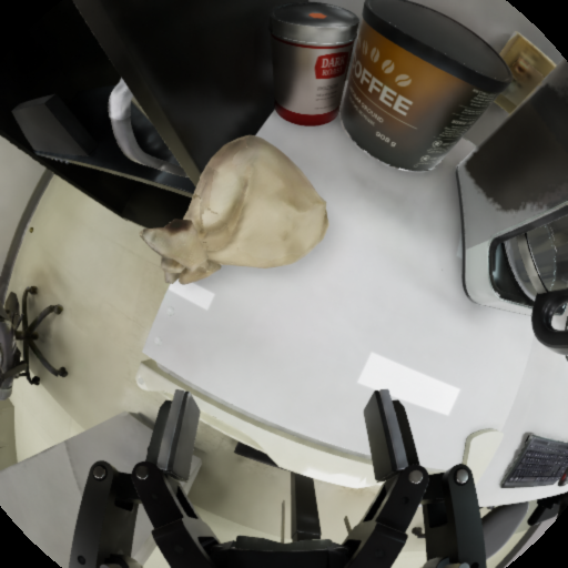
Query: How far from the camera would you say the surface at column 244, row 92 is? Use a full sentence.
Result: The scene depth at the surface at column 244, row 92 is 22.2 cm.
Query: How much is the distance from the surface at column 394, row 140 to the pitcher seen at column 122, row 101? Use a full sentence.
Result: The distance of the surface at column 394, row 140 from the pitcher seen at column 122, row 101 is about 28.3 cm.
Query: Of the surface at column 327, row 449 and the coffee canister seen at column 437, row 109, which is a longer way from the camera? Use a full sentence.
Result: In this photo, of the surface at column 327, row 449 and the coffee canister seen at column 437, row 109, the more distant one is the surface at column 327, row 449.
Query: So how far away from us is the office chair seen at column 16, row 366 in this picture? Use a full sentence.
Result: In camera coordinates, the office chair seen at column 16, row 366 has a depth of 64.2 cm.
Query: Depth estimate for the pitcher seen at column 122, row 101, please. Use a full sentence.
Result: By my estimate, the pitcher seen at column 122, row 101 is 15.9 cm from the camera.
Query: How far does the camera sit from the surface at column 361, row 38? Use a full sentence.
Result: From the viewpoint of this photo, the surface at column 361, row 38 is 14.5 cm away.
